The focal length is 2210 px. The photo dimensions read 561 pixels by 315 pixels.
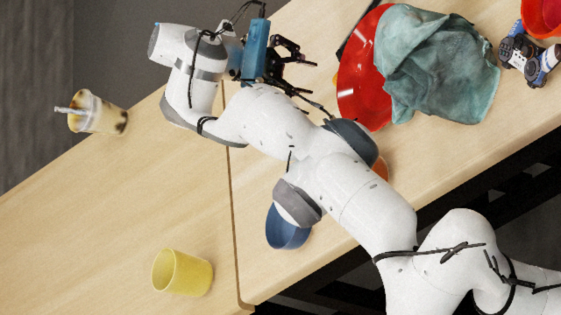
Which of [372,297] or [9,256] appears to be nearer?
[372,297]

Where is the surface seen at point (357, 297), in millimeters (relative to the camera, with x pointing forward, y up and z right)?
(4681, -296, 163)

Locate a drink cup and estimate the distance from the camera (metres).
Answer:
[83,106], 5.092 metres

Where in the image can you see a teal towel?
(445, 55)

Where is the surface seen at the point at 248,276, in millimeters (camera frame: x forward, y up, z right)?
(4586, -247, -66)

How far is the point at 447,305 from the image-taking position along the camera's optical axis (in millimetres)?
3750

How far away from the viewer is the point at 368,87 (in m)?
4.364

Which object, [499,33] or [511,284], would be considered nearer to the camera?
[511,284]

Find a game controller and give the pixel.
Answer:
(514, 49)

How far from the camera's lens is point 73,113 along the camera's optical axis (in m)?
5.059

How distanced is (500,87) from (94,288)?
143.8 cm

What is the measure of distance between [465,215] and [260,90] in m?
0.499

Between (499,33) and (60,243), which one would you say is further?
(60,243)

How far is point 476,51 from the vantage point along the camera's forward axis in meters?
4.049

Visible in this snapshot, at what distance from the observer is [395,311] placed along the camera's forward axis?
3778mm

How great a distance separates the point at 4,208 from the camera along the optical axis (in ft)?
18.312

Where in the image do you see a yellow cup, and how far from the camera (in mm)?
(185, 273), 4642 mm

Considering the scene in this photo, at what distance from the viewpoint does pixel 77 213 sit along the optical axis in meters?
5.258

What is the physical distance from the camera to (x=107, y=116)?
510.3 cm

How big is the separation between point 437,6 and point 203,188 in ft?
2.693

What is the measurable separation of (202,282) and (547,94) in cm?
106.9
